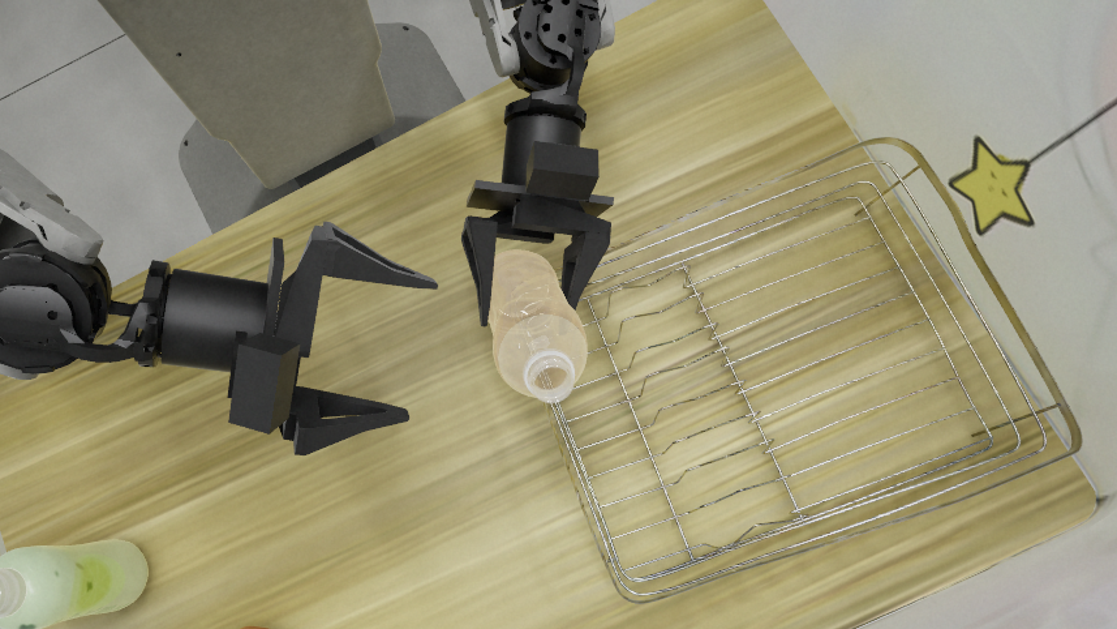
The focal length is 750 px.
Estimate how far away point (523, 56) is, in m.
0.55
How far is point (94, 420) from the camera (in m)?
0.80
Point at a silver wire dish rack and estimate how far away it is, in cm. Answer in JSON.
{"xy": [1010, 312], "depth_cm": 64.2}
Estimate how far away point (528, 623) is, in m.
0.73
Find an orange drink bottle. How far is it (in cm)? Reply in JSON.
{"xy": [554, 338], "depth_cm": 46.2}
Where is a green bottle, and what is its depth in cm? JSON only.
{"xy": [51, 570], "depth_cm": 61.6}
